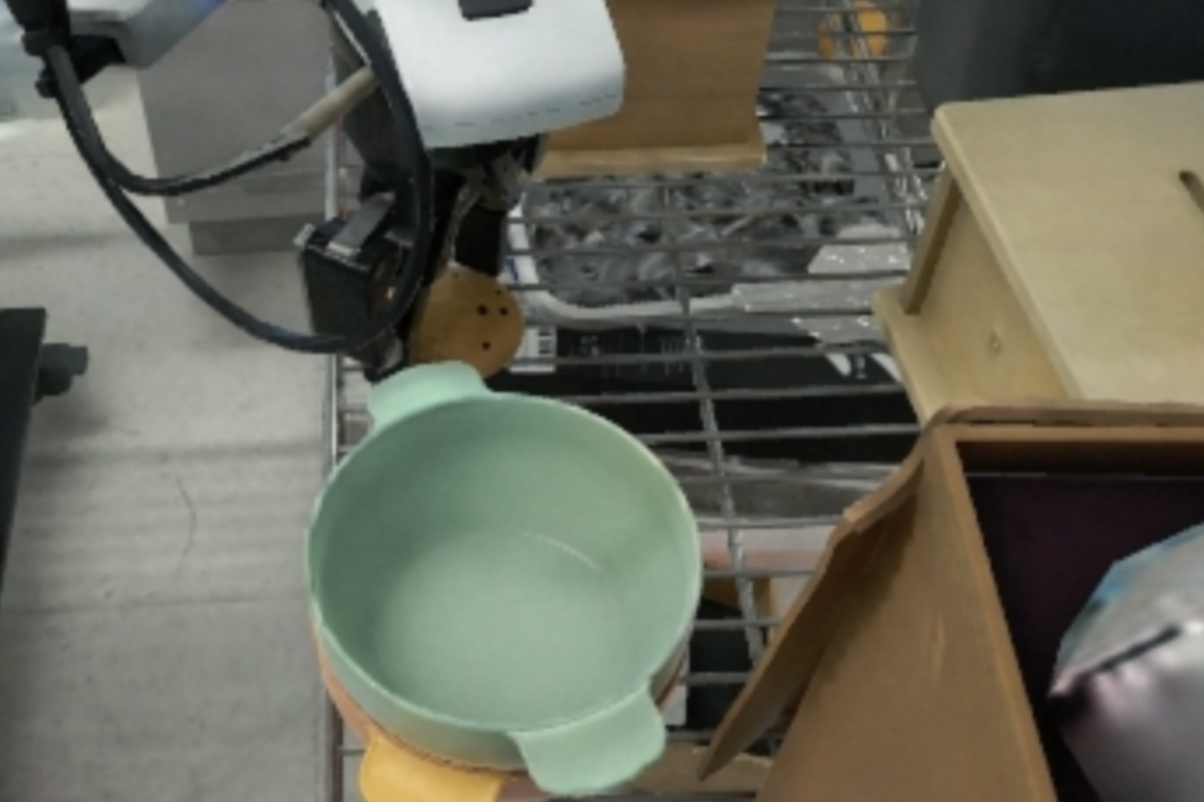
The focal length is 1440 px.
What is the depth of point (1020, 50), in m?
0.574
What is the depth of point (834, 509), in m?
1.161
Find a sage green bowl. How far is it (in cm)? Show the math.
Pixel: (505, 614)
Endpoints: (311, 513), (688, 639)
Apparent span = sqrt((688 - 311)**2 + (639 - 513)**2) = 397 px
Physical span ~ 12.0 cm
Distance from the camera = focal length * physical span / apparent span = 1440 * 12.0 / 397 = 43.5 cm
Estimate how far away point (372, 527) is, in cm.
47.8
